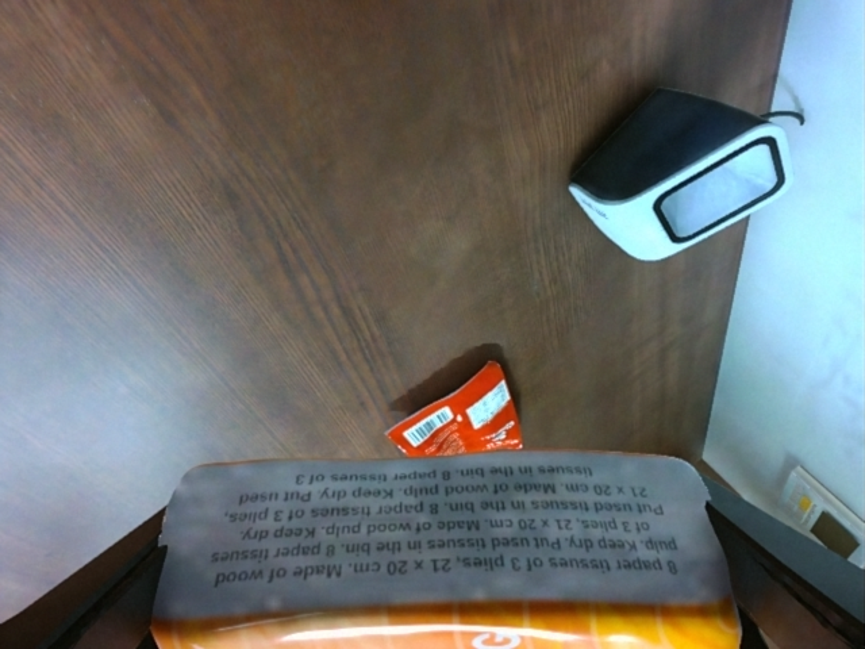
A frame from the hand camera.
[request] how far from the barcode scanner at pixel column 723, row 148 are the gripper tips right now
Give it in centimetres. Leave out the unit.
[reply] 36.9
